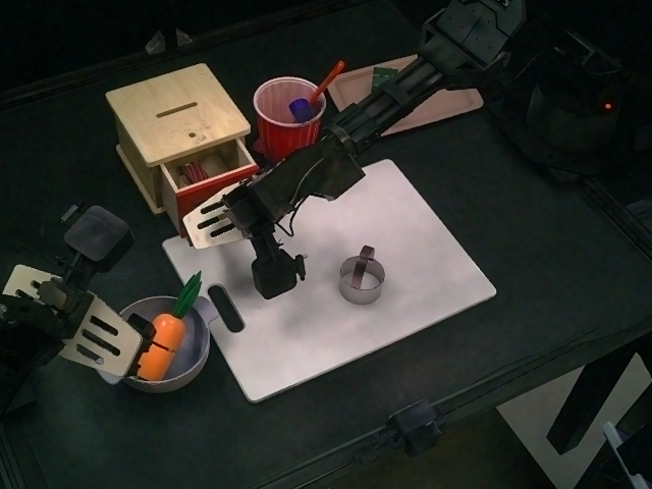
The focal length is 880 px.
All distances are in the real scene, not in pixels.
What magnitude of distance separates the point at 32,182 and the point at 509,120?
701 millimetres

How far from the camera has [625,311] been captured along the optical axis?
114.3cm

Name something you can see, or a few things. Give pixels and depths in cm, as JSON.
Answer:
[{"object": "orange toy carrot", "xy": [168, 326], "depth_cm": 100.8}, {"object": "orange utensil", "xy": [337, 67], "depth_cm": 113.8}, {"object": "metal cylinder", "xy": [368, 257], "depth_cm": 107.4}, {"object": "blue utensil", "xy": [299, 109], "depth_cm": 112.3}]

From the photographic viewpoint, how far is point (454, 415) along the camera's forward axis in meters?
1.038

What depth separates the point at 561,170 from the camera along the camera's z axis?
1.264 meters

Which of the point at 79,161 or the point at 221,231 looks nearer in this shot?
the point at 221,231

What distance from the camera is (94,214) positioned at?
2.597ft

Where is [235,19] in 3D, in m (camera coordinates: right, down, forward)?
(-0.151, -0.376, 1.467)

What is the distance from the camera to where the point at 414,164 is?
1.290m

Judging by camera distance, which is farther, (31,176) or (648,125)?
(648,125)

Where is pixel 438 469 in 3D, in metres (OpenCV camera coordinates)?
(0.232, 0.462, 1.802)

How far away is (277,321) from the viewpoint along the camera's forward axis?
1.095m

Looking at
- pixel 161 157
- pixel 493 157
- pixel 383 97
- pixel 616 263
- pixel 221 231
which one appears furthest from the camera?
pixel 493 157

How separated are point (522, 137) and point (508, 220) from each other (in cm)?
14.6

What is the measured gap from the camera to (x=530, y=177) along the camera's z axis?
1.286 m

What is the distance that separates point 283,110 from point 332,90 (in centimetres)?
13.1

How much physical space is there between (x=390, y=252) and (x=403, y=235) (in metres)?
0.035

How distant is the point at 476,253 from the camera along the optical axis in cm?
119.0
